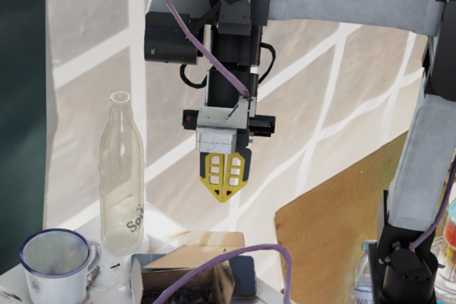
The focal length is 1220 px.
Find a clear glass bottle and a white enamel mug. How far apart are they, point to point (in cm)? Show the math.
Clear glass bottle: pixel (119, 229), depth ≈ 160.2 cm
White enamel mug: pixel (63, 290), depth ≈ 152.1 cm
Gap across the image ≈ 9.9 cm
Depth gap = 160.2 - 152.1 = 8.1 cm
Distance = √(gap across the image² + depth gap²) = √(9.9² + 8.1²) = 12.8 cm
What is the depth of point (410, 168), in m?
1.403
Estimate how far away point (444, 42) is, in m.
1.267
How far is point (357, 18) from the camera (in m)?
1.287
